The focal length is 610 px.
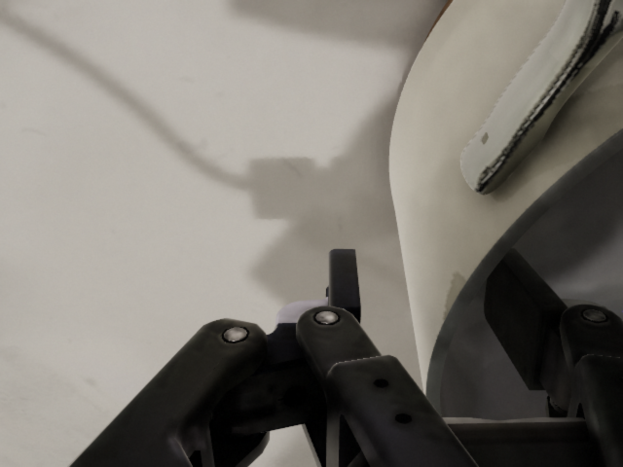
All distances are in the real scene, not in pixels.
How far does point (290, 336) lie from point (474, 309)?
154 mm

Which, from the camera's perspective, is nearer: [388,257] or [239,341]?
[239,341]

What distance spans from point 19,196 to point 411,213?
0.17 metres

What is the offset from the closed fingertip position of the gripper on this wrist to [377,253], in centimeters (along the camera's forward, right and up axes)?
(11.4, 0.0, 0.3)

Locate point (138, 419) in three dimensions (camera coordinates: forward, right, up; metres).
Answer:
(0.096, -0.027, -0.029)

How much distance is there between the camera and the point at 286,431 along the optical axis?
15.16 inches

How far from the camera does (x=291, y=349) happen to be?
0.408 feet

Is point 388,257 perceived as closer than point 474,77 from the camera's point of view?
No

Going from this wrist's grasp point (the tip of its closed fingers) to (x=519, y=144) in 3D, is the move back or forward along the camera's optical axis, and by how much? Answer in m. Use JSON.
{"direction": "back", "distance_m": 0.054}

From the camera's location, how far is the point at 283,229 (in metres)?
0.28

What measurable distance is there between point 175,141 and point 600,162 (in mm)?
172

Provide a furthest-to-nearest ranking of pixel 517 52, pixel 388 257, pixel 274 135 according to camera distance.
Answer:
pixel 388 257 > pixel 274 135 > pixel 517 52

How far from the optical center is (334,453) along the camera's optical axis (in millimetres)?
107

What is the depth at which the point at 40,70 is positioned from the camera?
0.22 meters

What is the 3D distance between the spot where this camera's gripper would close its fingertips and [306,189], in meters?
0.10

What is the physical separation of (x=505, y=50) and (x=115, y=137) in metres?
0.15

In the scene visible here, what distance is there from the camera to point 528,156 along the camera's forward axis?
12.3 centimetres

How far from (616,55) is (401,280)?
0.19 meters

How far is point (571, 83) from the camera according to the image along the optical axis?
0.11 m

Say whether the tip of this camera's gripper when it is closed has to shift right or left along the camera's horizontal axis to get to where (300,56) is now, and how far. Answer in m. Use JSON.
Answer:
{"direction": "left", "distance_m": 0.035}

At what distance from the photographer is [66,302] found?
301mm

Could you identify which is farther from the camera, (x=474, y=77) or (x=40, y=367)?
(x=40, y=367)

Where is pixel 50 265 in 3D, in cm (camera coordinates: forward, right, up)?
(28.5, -12.2, -1.5)

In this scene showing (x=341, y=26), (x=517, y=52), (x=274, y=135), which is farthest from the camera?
(x=274, y=135)

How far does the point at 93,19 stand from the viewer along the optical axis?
0.690 feet

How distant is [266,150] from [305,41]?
0.05 meters

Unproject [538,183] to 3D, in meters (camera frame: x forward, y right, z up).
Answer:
(0.117, 0.044, 0.010)
